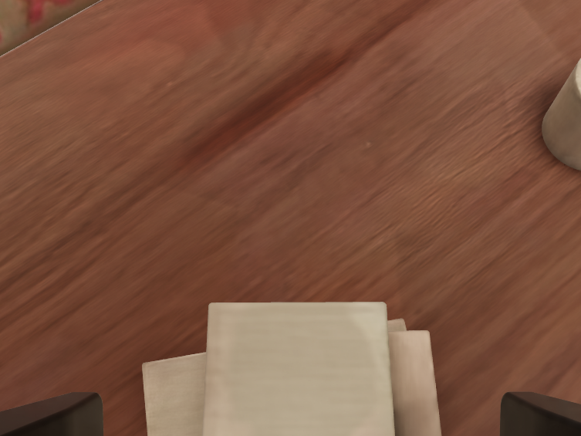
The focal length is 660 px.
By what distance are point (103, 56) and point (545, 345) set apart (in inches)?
6.93

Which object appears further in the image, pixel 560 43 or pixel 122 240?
pixel 560 43

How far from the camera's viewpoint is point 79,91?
23.0 centimetres

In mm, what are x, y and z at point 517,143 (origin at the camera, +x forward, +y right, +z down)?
(221, 76, -25)

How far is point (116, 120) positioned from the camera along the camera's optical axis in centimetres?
22.5

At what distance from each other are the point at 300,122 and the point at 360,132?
2.1 cm

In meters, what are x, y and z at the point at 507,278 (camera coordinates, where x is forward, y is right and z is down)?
(0.201, 0.066, 0.018)

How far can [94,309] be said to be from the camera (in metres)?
0.198

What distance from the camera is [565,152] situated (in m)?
0.212

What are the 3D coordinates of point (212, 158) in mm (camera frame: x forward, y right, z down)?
(219, -26, -20)

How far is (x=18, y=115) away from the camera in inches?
8.91

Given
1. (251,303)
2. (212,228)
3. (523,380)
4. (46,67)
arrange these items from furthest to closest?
(46,67) > (212,228) > (523,380) > (251,303)

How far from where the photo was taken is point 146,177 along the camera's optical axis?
0.709 feet

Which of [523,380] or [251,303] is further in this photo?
[523,380]

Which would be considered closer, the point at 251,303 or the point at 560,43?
the point at 251,303

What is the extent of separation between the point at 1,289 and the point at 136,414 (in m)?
0.058

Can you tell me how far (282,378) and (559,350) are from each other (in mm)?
120

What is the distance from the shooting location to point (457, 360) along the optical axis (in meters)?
0.191

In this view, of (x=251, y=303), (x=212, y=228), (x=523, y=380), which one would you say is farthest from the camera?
(x=212, y=228)

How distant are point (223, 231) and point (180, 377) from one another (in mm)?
69

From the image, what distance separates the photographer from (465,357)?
0.627 feet

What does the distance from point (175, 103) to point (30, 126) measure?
0.050 m

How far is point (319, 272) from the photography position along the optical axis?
20.2cm
